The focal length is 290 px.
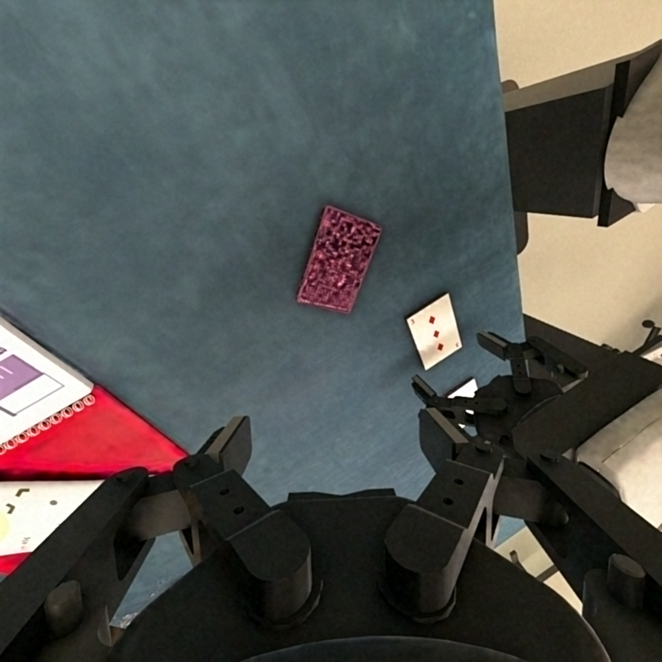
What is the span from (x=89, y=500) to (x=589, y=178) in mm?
518

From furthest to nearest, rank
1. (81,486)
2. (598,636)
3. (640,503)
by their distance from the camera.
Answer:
(81,486)
(640,503)
(598,636)

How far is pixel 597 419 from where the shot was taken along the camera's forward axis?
16.1 cm

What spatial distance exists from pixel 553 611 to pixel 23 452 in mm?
376

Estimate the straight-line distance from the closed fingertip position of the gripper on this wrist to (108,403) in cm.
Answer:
23.1

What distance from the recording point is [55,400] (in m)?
0.238

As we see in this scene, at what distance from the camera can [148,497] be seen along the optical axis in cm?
8.9

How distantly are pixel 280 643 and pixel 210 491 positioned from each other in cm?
3.8

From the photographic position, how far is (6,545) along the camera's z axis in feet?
0.845

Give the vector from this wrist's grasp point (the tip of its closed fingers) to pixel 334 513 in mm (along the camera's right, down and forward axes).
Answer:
(-1, -2, -76)

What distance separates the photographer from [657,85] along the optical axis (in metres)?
0.279

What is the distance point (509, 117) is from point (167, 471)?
621 mm

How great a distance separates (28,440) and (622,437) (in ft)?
1.395

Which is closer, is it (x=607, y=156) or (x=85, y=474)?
(x=85, y=474)

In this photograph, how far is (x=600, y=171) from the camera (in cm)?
33.6

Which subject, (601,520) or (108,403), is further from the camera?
(108,403)

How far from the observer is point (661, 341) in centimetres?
55.7

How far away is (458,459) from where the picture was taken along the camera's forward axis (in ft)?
0.309

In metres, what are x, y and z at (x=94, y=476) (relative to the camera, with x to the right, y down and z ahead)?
(-0.237, 0.145, 0.285)

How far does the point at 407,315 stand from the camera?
0.330 m

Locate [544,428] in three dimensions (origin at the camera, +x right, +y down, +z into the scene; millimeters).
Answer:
(127, 58, 169)

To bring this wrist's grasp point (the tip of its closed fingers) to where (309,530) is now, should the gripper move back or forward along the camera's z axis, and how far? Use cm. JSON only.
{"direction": "back", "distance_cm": 8.1}

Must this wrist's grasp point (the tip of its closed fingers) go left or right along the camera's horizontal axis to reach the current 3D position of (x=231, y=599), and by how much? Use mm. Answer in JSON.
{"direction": "left", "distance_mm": 21}

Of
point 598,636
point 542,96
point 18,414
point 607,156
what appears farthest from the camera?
point 542,96

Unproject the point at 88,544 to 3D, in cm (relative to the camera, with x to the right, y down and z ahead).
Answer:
(-5.6, 4.9, 6.6)

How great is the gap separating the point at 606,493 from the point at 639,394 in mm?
132

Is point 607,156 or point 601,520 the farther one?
point 607,156
